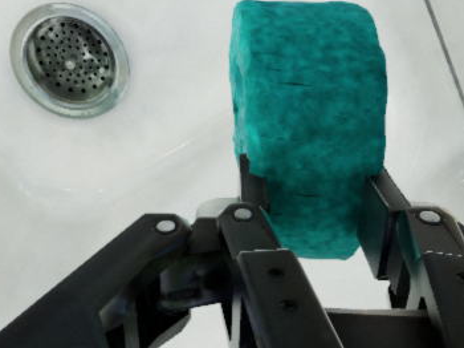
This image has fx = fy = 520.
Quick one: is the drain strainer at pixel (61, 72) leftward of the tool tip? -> Yes.
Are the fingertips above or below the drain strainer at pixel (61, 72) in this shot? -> Below.
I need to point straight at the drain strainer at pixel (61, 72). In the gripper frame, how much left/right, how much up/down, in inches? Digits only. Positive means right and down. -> -7.3, 2.3
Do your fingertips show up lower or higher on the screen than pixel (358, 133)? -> Lower.
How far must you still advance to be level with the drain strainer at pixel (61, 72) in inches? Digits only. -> 14.3
